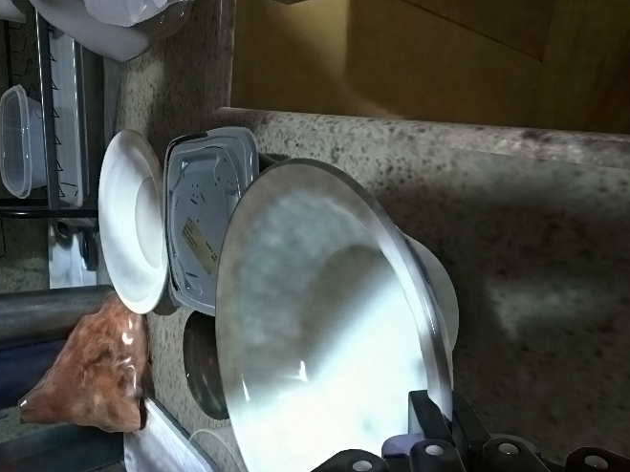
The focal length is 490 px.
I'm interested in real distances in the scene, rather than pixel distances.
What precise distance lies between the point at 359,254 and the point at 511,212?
10.6 cm

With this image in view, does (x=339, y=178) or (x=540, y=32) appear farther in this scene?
(x=540, y=32)

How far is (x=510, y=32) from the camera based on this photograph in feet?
2.945

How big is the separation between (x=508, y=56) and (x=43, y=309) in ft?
2.922

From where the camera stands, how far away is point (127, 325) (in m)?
0.692

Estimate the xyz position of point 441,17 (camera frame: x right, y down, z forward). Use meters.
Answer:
(0.198, -0.338, 0.782)

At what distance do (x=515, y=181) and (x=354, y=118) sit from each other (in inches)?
5.86

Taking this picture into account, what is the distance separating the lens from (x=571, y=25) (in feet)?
3.490

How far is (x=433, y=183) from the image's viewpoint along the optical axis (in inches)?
12.73

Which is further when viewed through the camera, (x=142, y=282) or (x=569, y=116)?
(x=569, y=116)

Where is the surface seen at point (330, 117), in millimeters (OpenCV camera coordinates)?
(13, -96, 408)

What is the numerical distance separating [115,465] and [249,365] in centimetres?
71.8

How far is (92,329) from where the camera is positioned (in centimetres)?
71.8

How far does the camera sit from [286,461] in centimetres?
25.3

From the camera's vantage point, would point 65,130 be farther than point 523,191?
Yes

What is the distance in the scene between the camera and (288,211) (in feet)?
0.780

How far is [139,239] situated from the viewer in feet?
2.249
